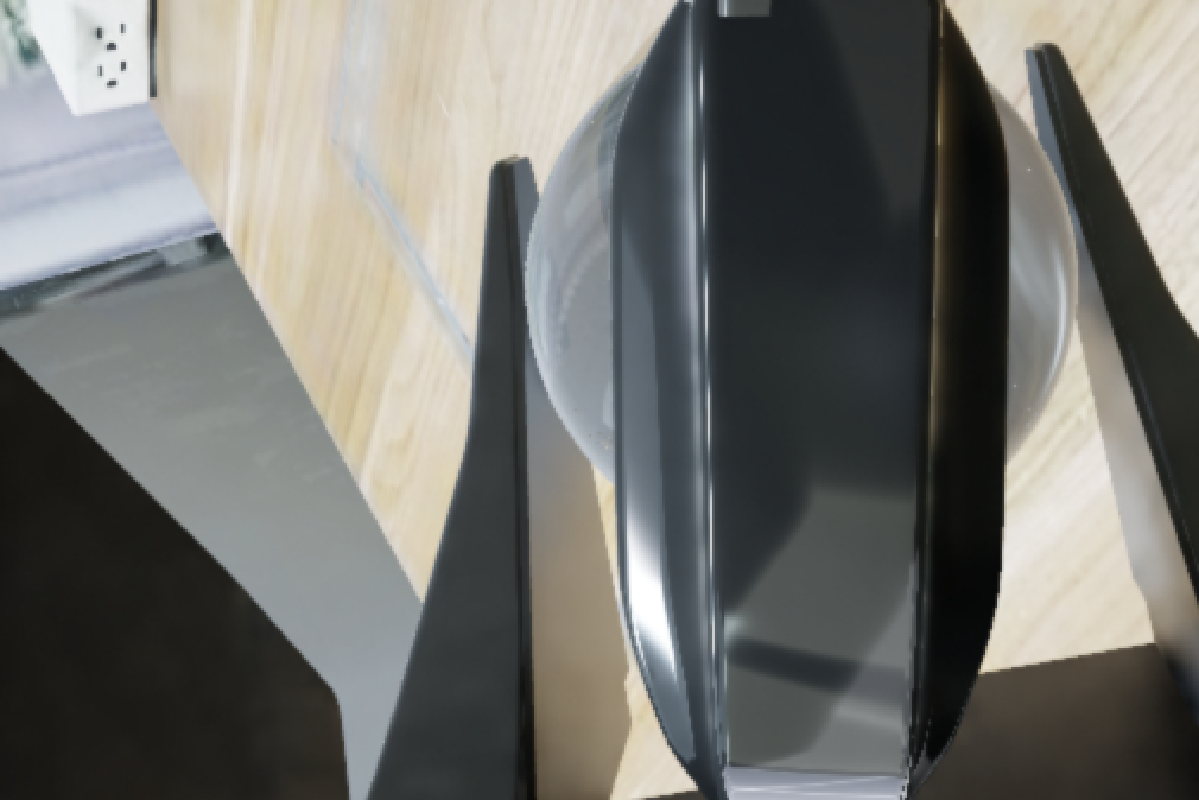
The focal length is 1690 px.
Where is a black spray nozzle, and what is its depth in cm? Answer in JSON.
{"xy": [834, 136], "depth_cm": 10.3}
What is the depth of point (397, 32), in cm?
66.5
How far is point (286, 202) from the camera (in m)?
0.852
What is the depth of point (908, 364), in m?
0.109
